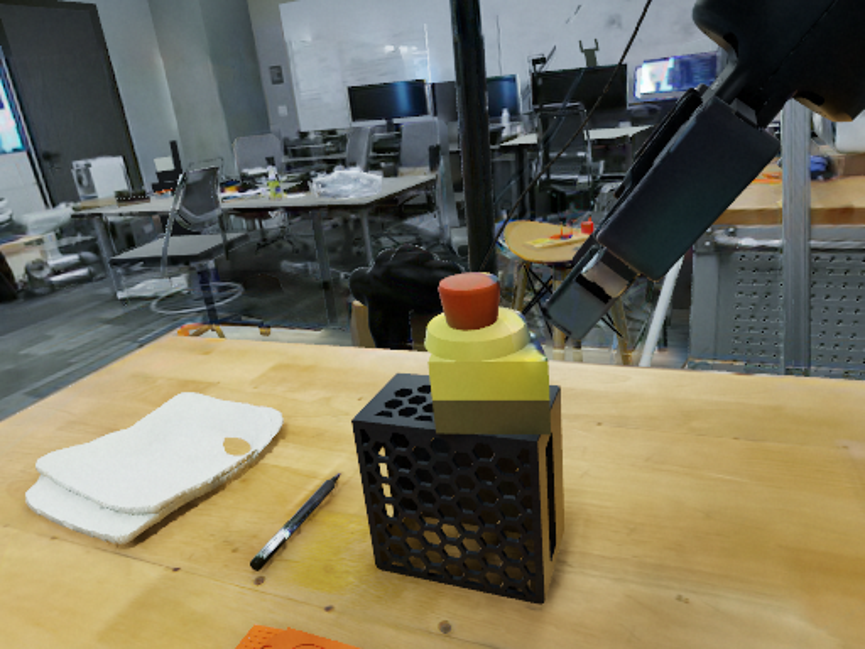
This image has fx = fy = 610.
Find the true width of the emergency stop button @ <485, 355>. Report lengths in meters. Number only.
0.072
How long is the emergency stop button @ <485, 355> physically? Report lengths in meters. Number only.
0.105
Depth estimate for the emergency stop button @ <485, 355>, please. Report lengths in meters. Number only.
0.381
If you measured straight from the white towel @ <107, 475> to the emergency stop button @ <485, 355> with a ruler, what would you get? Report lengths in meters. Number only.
0.457
